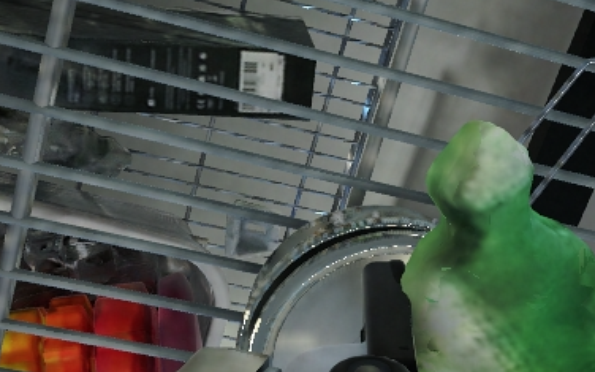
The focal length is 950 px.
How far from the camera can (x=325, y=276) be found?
1.014 feet

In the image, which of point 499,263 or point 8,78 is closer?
point 499,263

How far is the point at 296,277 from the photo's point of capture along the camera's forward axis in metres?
0.305

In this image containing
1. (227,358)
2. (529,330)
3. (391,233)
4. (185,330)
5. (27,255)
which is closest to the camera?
(227,358)

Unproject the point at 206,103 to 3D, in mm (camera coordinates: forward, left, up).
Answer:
(794, 76, 69)

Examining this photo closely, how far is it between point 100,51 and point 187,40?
0.071m

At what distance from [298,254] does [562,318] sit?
16.3cm

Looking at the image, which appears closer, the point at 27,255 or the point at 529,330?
the point at 529,330

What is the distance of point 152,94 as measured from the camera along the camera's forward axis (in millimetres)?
786

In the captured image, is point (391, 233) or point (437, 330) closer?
point (437, 330)

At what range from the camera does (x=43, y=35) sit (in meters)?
0.761

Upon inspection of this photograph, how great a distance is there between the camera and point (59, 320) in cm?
75.1

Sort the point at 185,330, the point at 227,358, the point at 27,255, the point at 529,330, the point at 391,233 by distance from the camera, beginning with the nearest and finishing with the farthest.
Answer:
the point at 227,358 < the point at 529,330 < the point at 391,233 < the point at 185,330 < the point at 27,255

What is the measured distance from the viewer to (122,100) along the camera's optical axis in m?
0.785

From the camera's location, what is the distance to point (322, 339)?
12.36 inches

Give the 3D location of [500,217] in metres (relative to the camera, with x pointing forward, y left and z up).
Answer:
(0.142, -0.031, -0.005)

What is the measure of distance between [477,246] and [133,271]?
2.442ft

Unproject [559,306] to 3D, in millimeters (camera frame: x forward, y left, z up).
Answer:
(144, -40, -18)

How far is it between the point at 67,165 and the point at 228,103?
0.618 feet

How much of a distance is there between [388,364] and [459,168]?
3.4cm

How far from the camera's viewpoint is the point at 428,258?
5.90 inches

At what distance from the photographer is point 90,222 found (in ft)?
2.624
